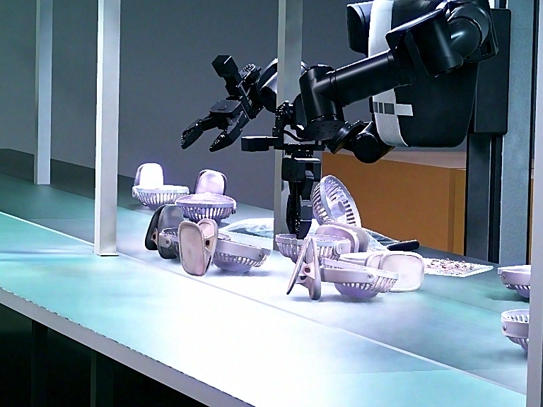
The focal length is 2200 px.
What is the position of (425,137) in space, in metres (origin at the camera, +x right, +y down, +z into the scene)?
(0.334, -0.144, 4.774)

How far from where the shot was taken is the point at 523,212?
4911mm

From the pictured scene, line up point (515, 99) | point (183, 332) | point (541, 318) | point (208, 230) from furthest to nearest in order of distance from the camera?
point (515, 99) → point (208, 230) → point (183, 332) → point (541, 318)

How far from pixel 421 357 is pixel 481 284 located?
102.2 cm

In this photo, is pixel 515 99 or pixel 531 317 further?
pixel 515 99

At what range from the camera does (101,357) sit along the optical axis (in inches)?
189.31

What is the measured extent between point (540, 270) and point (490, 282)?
1498 mm

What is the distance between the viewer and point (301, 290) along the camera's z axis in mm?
4232

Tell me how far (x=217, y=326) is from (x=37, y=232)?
1645 millimetres

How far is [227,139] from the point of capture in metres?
5.13

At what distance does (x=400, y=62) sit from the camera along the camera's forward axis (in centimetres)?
432.4

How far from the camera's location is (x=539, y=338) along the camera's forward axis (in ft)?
9.63

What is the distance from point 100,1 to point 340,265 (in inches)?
40.32

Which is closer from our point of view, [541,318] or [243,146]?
[541,318]

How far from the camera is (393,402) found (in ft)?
9.80

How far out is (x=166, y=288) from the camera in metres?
4.20

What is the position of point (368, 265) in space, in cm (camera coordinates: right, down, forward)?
(18.7, 12.0, 424.7)
